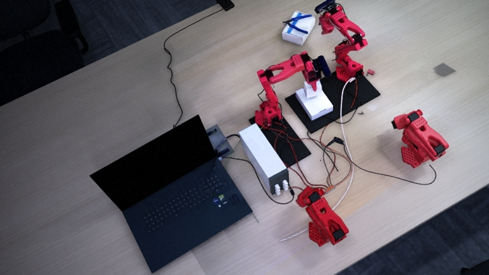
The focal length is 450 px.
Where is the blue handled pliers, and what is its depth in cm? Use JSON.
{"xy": [306, 32], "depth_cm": 188.7}
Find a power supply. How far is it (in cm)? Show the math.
Pixel: (260, 161)
Opposite edges: (245, 128), (285, 190)
Size in pixels = √((285 − 245)² + (190 − 128)²) = 74 px
Physical size ≈ 26.3 cm
Depth = focal length × physical size / size in pixels = 450 × 26.3 / 74 = 159.9 cm
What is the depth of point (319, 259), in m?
1.481
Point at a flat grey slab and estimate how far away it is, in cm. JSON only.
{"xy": [444, 71], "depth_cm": 177.3}
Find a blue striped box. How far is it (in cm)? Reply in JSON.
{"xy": [307, 24], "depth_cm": 192.0}
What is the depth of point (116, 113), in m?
1.870
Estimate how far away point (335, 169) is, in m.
1.629
